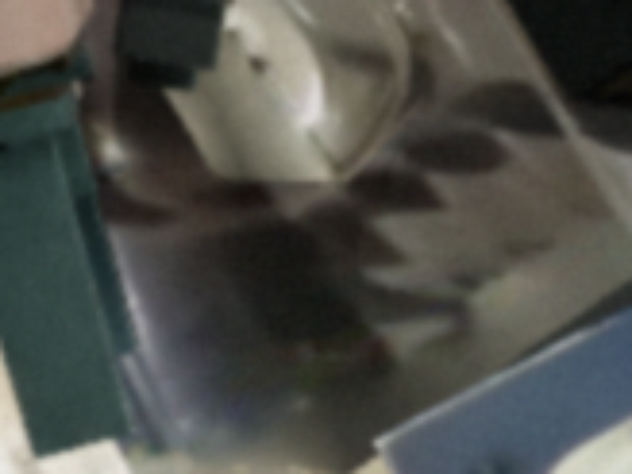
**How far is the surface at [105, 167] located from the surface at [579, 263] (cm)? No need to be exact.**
21 cm

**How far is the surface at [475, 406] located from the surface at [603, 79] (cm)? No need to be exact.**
19 cm

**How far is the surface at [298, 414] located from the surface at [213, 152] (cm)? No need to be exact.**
11 cm

